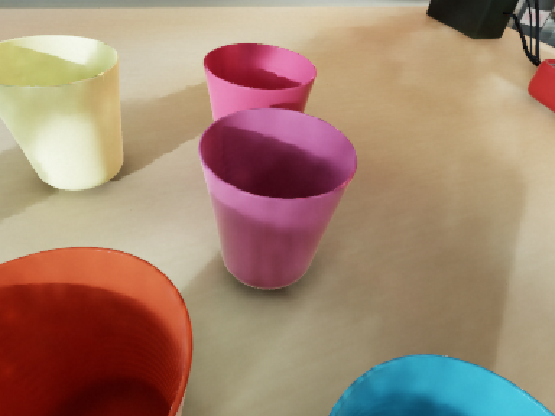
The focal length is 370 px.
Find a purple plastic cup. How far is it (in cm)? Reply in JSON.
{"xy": [286, 202], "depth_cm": 15.1}
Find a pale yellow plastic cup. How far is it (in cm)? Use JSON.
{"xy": [81, 85], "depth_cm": 20.4}
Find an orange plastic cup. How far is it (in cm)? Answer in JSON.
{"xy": [81, 357], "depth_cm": 14.8}
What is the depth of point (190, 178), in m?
0.28
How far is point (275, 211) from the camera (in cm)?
15.5
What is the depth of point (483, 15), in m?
0.63
